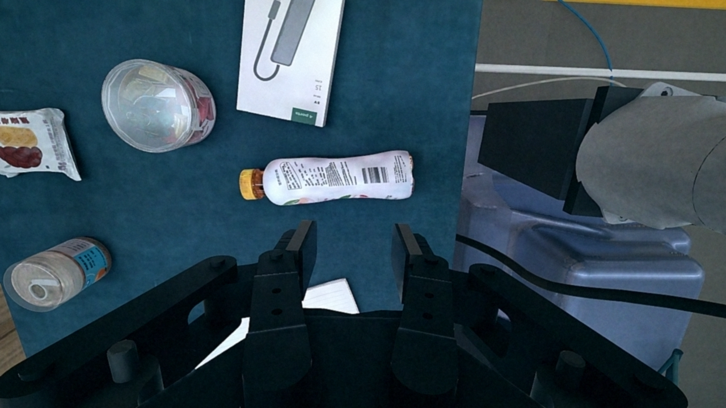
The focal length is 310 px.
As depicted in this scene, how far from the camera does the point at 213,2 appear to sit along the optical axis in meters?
0.376

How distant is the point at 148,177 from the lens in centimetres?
43.8

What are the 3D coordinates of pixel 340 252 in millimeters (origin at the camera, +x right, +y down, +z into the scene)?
(-34, 73, 472)

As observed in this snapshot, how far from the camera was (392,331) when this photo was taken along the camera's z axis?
0.253ft

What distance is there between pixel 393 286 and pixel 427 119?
0.256 metres

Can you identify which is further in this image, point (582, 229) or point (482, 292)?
point (582, 229)

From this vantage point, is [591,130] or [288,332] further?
[591,130]

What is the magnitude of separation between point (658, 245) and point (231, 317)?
65.7cm

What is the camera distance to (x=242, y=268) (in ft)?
0.365

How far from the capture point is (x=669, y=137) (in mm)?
318

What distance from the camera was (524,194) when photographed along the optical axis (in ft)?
2.382

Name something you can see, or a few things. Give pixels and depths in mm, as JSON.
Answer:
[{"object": "white snack packet", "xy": [45, 133], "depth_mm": 400}, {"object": "jar", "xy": [92, 252], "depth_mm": 442}, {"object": "white usb hub box", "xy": [282, 75], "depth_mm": 380}, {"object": "white bottle", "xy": [383, 180], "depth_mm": 379}]

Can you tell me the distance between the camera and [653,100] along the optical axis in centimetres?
36.8

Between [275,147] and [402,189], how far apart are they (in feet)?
0.599

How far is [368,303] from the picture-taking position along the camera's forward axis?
498 millimetres

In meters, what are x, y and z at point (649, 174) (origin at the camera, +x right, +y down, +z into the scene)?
(0.302, -0.031, 0.329)

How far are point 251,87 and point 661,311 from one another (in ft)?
2.181

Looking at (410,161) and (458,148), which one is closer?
(410,161)
